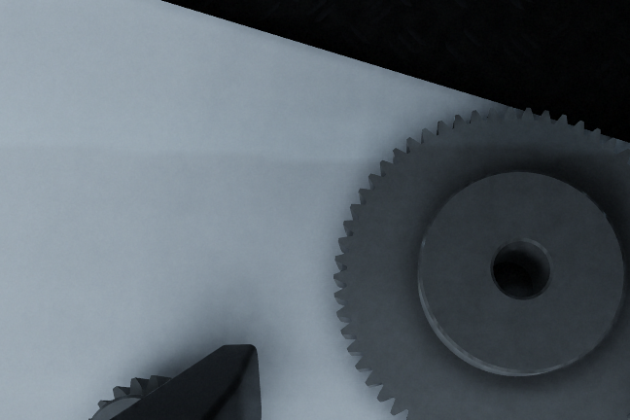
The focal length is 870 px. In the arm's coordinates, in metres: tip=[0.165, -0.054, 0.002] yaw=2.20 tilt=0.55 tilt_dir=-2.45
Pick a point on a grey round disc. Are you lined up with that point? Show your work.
Grey round disc: at (441, 289)
Spot straight below the gripper: (437, 389)
Gap right in the image ≈ 0.001 m
Gap up in the image ≈ 0.015 m
Image right, in the arm's axes = (cos(yaw), sin(yaw)) = (cos(2.20), sin(2.20)) = (-0.589, 0.808)
Image up, in the arm's axes = (-sin(yaw), cos(yaw)) = (-0.808, -0.589)
Move = gap right × image right + gap up × image up = 0.001 × (-0.589, 0.808) + 0.015 × (-0.808, -0.589) = (-0.013, -0.008) m
New position = tip + move = (0.165, -0.054) + (-0.013, -0.008) = (0.152, -0.062) m
Length of the move = √((-0.013)² + (-0.008)²) = 0.015 m
Lined up (within 0.02 m)? 0.015 < 0.02, so yes
